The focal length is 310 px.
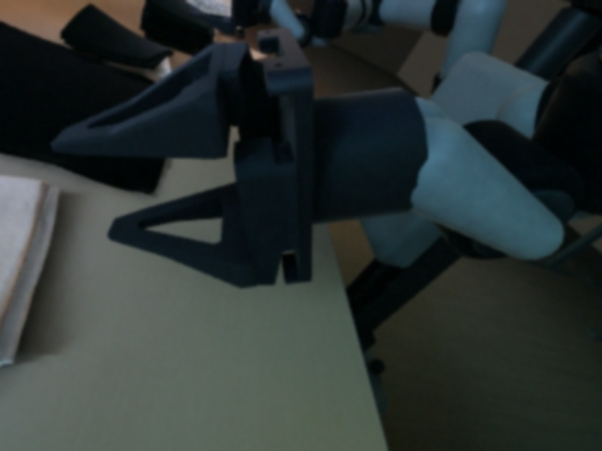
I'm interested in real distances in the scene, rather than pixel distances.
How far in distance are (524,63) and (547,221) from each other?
1.779ft

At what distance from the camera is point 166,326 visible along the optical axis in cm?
23.7

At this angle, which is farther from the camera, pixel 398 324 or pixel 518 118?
pixel 398 324

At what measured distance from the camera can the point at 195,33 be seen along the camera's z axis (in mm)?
696

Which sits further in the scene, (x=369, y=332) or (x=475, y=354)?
(x=475, y=354)

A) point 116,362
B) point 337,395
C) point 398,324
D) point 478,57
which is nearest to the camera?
point 116,362

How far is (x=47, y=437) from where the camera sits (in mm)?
159

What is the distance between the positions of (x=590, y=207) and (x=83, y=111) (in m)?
0.489

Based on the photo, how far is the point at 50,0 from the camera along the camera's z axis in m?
0.598

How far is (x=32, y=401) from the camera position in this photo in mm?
165

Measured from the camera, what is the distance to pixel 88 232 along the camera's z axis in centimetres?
26.1

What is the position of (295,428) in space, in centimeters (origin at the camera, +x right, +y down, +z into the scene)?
(-0.6, 15.1, 23.2)

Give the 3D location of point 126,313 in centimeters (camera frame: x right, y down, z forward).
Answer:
(-13.7, 6.9, 22.8)

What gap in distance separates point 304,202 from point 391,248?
0.607m

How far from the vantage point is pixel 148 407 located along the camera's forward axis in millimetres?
193

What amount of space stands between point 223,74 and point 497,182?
11.1 cm

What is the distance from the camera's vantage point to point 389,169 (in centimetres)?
12.5
